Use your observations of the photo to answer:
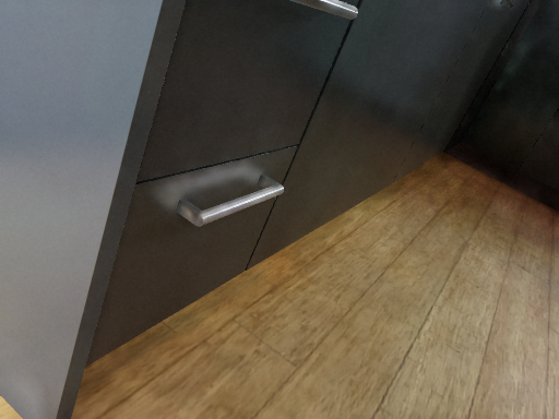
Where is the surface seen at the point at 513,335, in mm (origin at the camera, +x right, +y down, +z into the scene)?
(558, 301, 1161)

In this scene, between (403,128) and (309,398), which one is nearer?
(309,398)

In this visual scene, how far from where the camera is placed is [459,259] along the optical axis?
1445 millimetres

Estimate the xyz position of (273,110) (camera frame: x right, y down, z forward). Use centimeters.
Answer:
(-0.7, -11.5, 56.6)

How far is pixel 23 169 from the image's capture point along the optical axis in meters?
0.453

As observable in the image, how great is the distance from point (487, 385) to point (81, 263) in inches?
32.45

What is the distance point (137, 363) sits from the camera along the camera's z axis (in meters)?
0.679

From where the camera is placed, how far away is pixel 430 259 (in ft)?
4.485

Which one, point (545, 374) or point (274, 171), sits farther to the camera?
point (545, 374)

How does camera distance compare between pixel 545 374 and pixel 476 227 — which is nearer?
pixel 545 374

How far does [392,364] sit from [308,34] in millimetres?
619

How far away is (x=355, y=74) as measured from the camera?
0.720 m

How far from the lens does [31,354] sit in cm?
51.6

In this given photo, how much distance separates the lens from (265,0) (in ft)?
1.438

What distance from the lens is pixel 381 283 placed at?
1.141 m

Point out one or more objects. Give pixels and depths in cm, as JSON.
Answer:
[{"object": "door", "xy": [432, 130], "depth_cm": 158.9}, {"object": "drawer", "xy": [183, 223], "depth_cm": 52.9}]

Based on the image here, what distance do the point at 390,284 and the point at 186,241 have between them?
2.345 ft

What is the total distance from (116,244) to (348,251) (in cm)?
84.6
